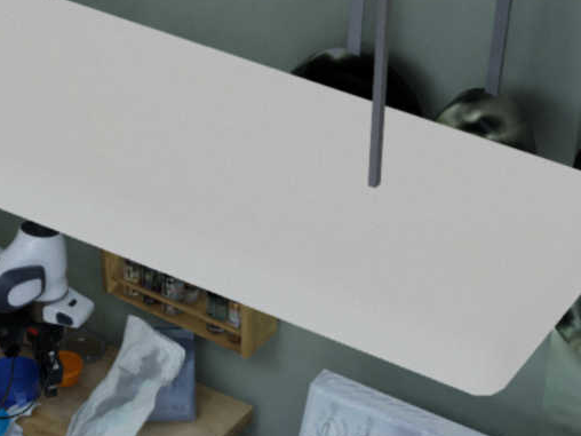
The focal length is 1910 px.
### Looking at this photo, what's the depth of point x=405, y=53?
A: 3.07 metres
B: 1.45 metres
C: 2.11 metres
A

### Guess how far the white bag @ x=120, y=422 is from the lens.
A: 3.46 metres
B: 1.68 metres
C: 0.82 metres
A

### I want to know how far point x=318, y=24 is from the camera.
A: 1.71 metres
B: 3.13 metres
B

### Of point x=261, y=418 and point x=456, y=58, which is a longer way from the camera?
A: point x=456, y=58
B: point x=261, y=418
B

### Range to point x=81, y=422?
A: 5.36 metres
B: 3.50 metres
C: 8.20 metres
B

